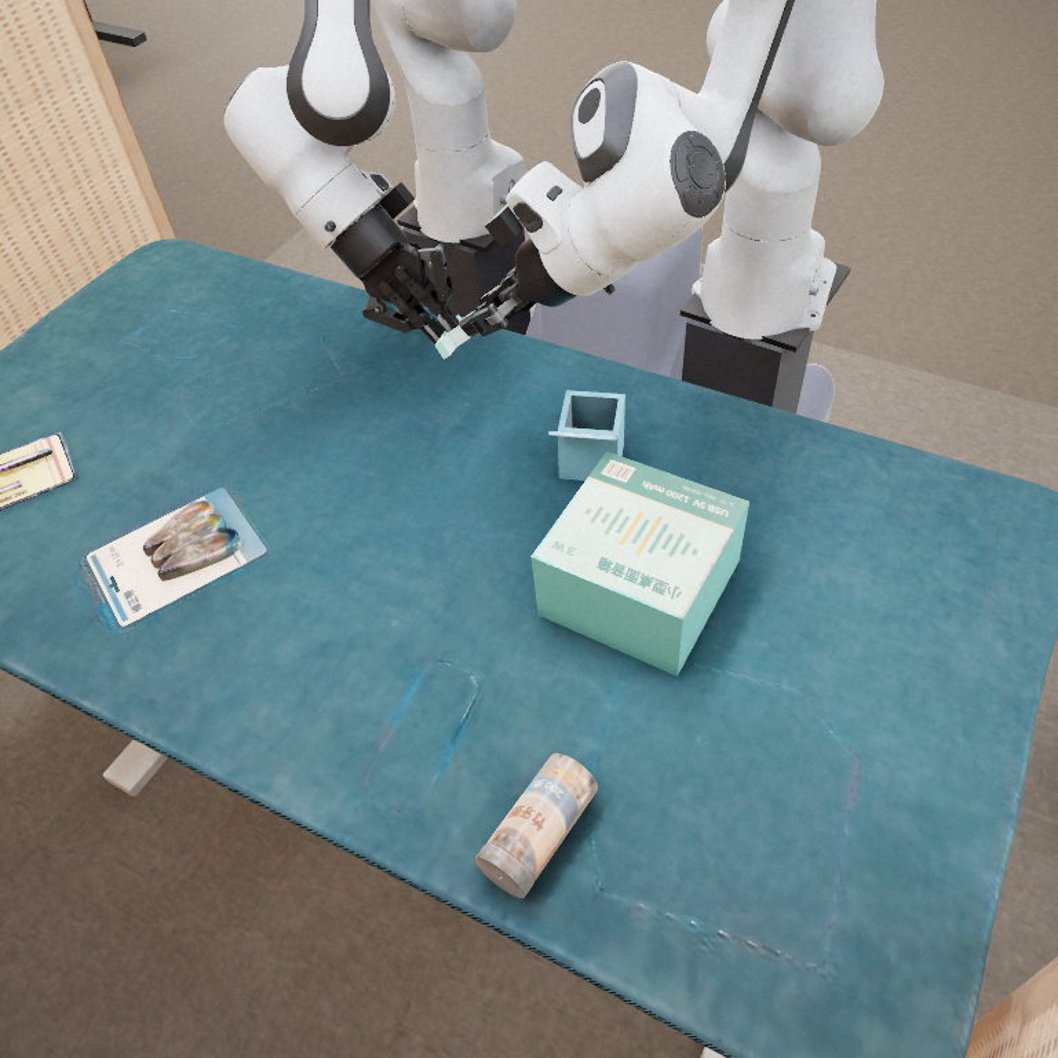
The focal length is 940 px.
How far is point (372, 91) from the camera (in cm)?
91.4
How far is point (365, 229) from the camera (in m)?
1.039
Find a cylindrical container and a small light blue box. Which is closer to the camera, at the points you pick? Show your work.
Cylindrical container: pixel (532, 810), depth ≈ 80.9 cm
Small light blue box: pixel (590, 423), depth ≈ 113.5 cm
Compare the depths: 80.9 < 113.5
Closer to the camera: cylindrical container
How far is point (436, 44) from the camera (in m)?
1.309
